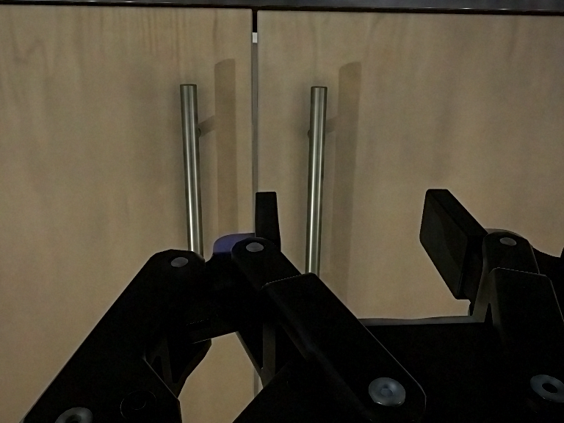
- fingertip plane to the spot at 454,78: 8 inches.
- left-right and up-down from the gripper axis to the spot at 191,37: Left 3 inches, up 1 inch.
- the spot at 454,78 lateral side relative to the gripper: Right.
- fingertip distance (the spot at 208,208): 9 inches.
- end effector to the spot at 191,37 axial: 8 inches.
